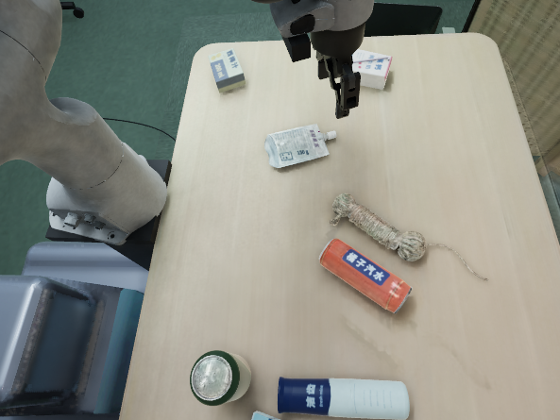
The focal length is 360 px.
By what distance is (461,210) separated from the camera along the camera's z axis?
63.2 cm

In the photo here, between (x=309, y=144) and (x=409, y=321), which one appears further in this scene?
(x=309, y=144)

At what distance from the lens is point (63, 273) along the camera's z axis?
40.57 inches

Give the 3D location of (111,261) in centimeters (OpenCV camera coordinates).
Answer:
(-47.9, 14.7, 101.8)

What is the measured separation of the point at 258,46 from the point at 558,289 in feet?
2.516

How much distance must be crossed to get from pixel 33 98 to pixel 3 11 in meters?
0.084

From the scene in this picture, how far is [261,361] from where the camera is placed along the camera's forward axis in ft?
1.827

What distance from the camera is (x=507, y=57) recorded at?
986mm

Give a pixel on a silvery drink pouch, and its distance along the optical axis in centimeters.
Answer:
(287, 155), 68.4 centimeters

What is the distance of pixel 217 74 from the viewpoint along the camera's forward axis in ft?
2.540

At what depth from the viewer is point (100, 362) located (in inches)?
29.03

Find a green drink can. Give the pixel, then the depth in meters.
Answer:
(221, 380), 0.447 meters

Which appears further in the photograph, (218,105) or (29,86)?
(218,105)

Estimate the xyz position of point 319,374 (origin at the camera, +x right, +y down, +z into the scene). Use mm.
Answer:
(60, 249, 542)

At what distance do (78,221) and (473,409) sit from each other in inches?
27.03

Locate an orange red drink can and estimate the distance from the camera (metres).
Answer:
(361,267), 0.551 metres

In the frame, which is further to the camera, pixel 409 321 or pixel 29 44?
pixel 409 321

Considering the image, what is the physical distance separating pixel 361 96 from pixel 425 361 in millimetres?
522

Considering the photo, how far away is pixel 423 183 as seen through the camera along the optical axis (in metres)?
0.660

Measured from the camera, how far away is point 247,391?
541 millimetres
